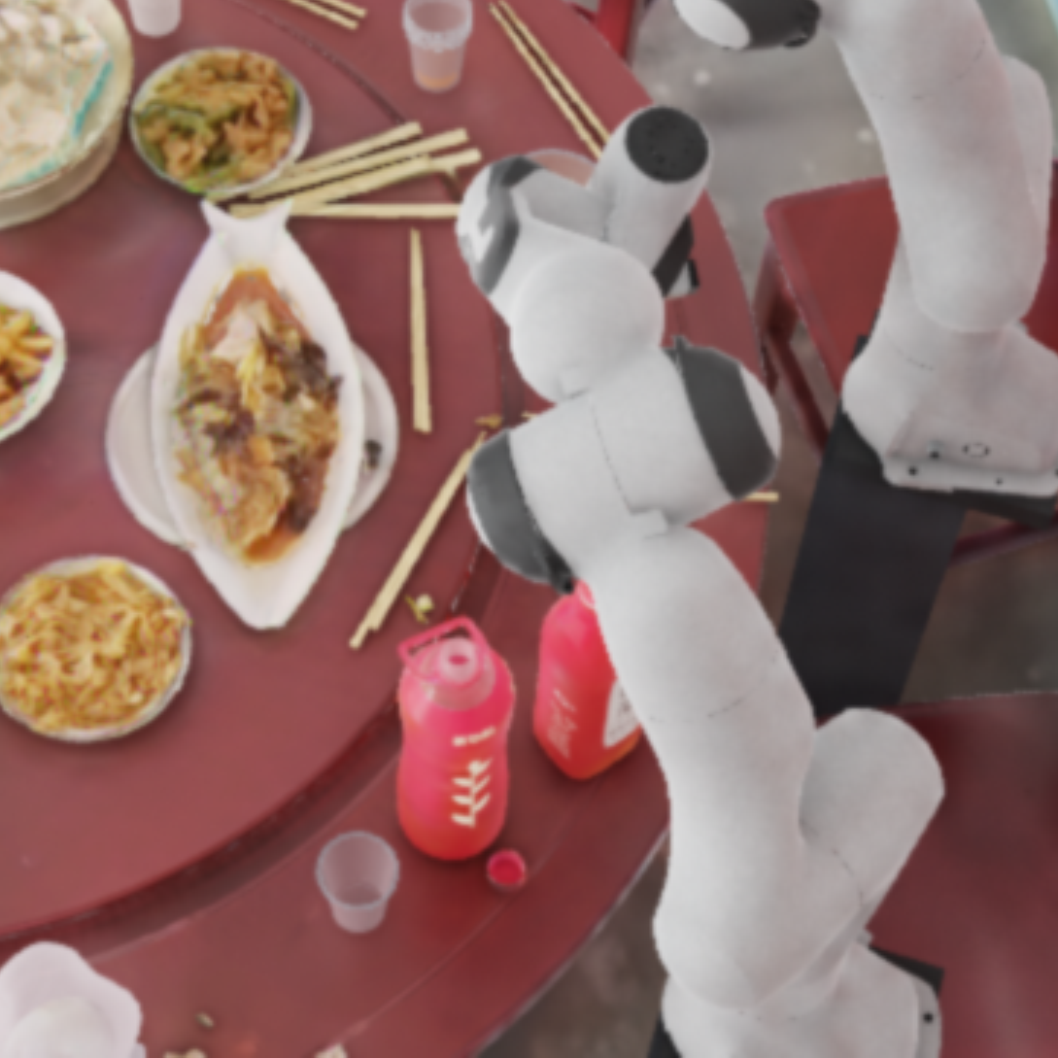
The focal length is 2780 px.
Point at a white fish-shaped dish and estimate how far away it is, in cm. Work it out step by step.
Location: (249, 598)
Edge pixels: (151, 412), (364, 412)
Size in pixels = 364 - 151 = 213 px
True size ≈ 19.5 cm
Depth = focal length * true size / size in pixels = 2780 * 19.5 / 213 = 254.5 cm
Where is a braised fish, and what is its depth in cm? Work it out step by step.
Location: (263, 464)
Edge pixels: (169, 415), (341, 415)
Size in pixels = 341 - 169 = 172 px
True size ≈ 15.8 cm
Depth = focal length * true size / size in pixels = 2780 * 15.8 / 172 = 255.4 cm
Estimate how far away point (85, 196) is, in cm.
272.0
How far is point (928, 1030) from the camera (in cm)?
226.1
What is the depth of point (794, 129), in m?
3.72
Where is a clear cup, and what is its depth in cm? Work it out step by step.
Location: (354, 858)
Edge pixels: (358, 830), (358, 932)
Size in pixels = 932 - 830 = 102 px
True size ≈ 9.0 cm
Depth = focal length * true size / size in pixels = 2780 * 9.0 / 102 = 245.3 cm
